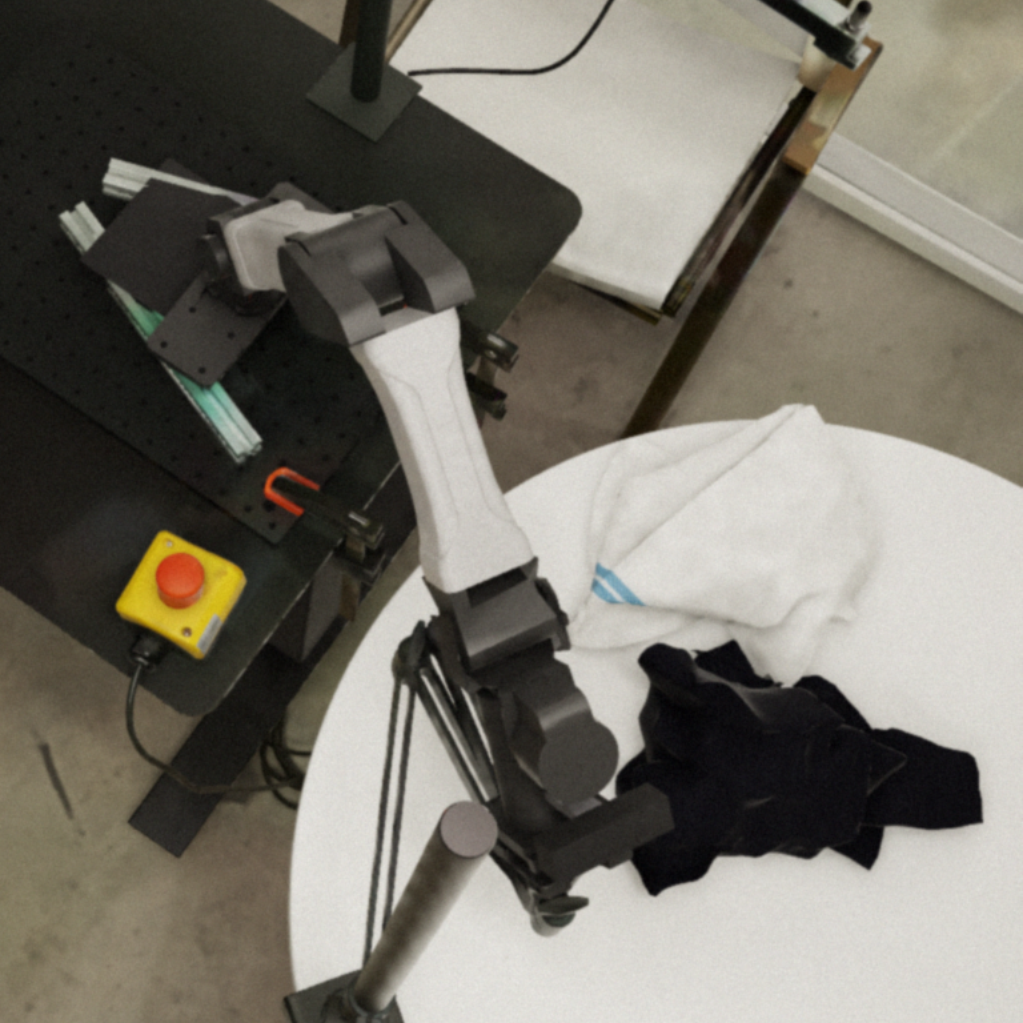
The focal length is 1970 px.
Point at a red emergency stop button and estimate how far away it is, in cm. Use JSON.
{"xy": [184, 594], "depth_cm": 151.9}
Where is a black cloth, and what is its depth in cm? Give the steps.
Pixel: (763, 774)
Edges: (616, 774), (921, 737)
Size in pixels = √((921 − 616)² + (774 − 737)²) = 307 px
Real size ≈ 25.9 cm
Distance from the camera = focal length × real size / size in pixels = 1970 × 25.9 / 307 = 166.2 cm
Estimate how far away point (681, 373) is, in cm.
243.6
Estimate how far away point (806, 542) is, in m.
1.705
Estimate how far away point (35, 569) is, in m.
1.624
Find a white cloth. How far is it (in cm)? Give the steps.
Pixel: (747, 517)
Edges: (592, 507), (874, 558)
Size in pixels = √((874 − 592)² + (558 − 507)²) = 287 px
Real size ≈ 25.4 cm
Distance from the camera = focal length × real size / size in pixels = 1970 × 25.4 / 287 = 174.3 cm
